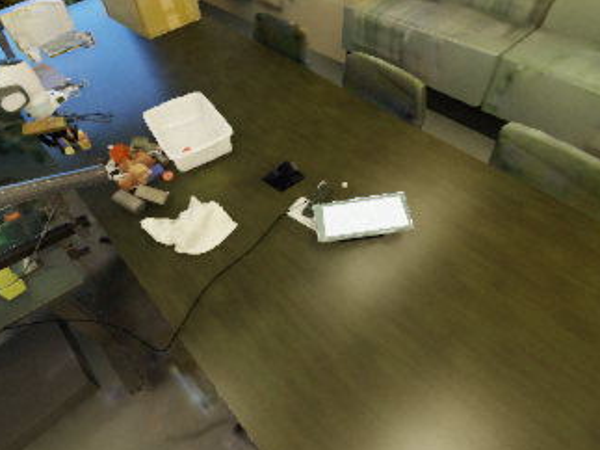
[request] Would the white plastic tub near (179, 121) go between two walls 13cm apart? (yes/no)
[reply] No
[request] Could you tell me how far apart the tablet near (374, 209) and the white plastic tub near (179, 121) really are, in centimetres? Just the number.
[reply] 96.6
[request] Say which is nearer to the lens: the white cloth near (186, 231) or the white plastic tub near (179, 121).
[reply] white cloth
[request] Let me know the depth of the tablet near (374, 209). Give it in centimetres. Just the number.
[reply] 116.5
